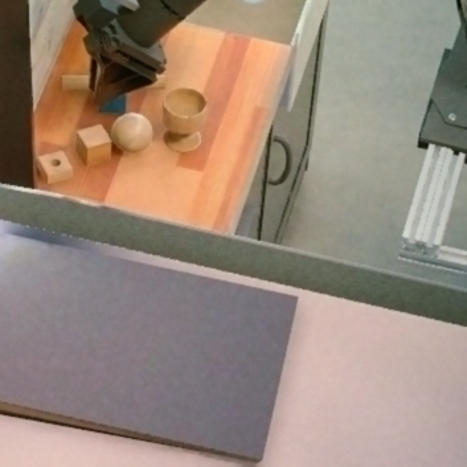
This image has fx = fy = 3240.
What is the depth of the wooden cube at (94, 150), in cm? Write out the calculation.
Real span ≈ 4.0 cm
Edge pixels: (88, 128), (98, 163)
Span in the image = sqrt((98 - 88)^2 + (163 - 128)^2) = 36 px
Distance from the camera = focal length * real span / span in the image = 3240 * 4.0 / 36 = 360.0 cm
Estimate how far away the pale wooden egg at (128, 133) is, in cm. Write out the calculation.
Real span ≈ 4.4 cm
Edge pixels: (111, 133), (151, 133)
Span in the image = 151 - 111 = 40 px
Distance from the camera = focal length * real span / span in the image = 3240 * 4.4 / 40 = 356.4 cm
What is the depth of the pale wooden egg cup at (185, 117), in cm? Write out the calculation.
Real span ≈ 7.0 cm
Edge pixels: (185, 87), (185, 151)
Span in the image = 151 - 87 = 64 px
Distance from the camera = focal length * real span / span in the image = 3240 * 7.0 / 64 = 354.4 cm
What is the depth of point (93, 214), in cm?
321.4
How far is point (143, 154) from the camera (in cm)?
351.8
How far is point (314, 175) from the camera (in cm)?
425.9
